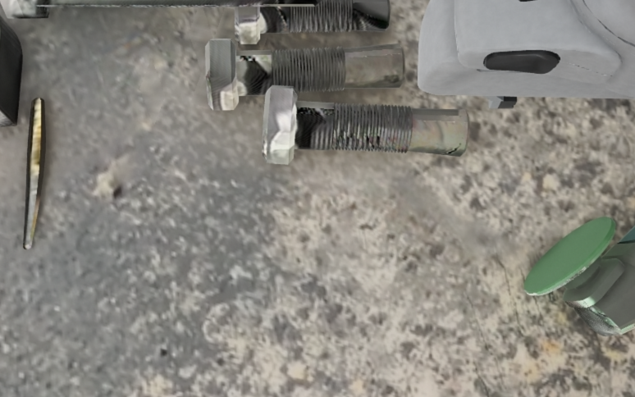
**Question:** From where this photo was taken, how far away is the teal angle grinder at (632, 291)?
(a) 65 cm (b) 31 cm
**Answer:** (a) 65 cm

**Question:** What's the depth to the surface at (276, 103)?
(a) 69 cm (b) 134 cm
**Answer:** (a) 69 cm

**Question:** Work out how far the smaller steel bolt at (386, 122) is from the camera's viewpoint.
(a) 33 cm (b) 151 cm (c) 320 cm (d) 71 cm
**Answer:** (d) 71 cm

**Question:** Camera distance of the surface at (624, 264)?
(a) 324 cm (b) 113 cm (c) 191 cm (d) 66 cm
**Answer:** (d) 66 cm

